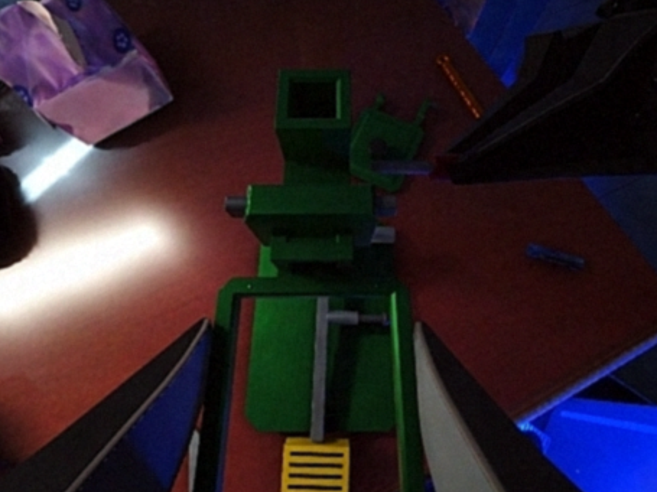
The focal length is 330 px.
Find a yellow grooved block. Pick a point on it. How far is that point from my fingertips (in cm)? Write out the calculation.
Where the fingertips would meet: at (314, 331), depth ≈ 10.2 cm
Yellow grooved block: at (314, 462), depth ≈ 20.9 cm
Ahead = object depth - fingertip depth = 20.9 - 10.2 = 10.7 cm
Right of the fingertips ≈ -0.9 cm
Down from the fingertips ≈ 12.3 cm
Total distance = √(ahead² + right² + down²) = √(10.7² + (-0.9)² + 12.3²) = 16.3 cm
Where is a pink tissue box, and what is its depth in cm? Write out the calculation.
Pixel: (93, 94)
Opposite edges: (24, 100), (125, 21)
Span in pixels = √((125 - 24)² + (100 - 21)²) = 128 px
True span ≈ 11.1 cm
Distance from the camera = focal length × true span / span in pixels = 330 × 11.1 / 128 = 28.6 cm
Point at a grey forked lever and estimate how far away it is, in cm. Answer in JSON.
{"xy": [319, 370], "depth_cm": 22.3}
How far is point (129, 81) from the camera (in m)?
0.30
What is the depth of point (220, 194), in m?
0.31
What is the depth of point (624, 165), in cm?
13.0
